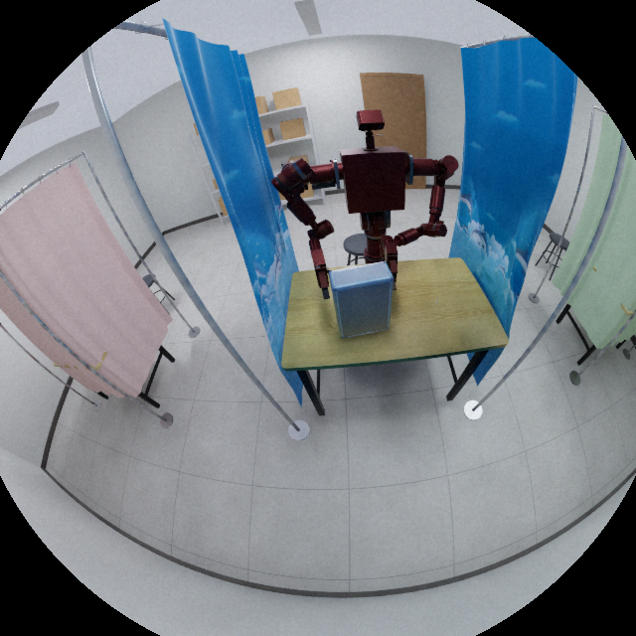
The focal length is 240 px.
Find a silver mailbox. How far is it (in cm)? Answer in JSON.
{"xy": [365, 312], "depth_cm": 88.8}
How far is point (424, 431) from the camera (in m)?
1.32
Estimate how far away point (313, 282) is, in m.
1.25
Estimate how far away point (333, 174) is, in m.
0.98
